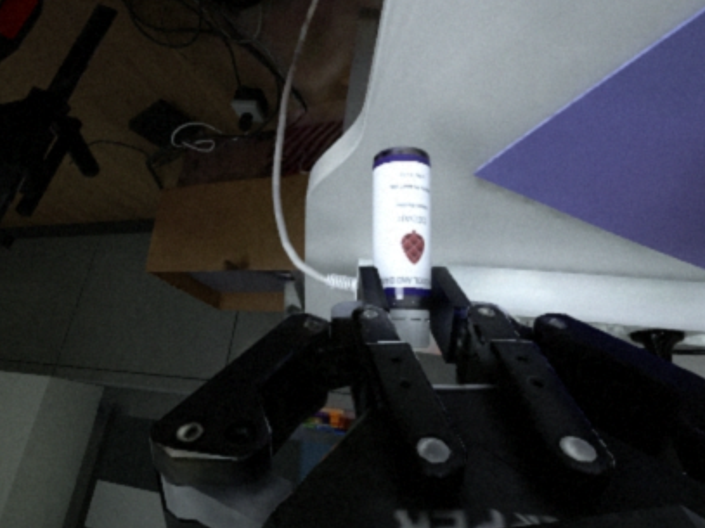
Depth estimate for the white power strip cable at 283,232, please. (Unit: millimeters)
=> 419 mm.
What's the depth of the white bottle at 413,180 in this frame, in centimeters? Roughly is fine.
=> 17 cm.
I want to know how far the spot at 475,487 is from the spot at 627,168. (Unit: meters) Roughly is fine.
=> 0.22 m.
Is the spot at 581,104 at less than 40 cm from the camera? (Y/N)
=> Y.
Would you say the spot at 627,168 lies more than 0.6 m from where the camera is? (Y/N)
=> N.
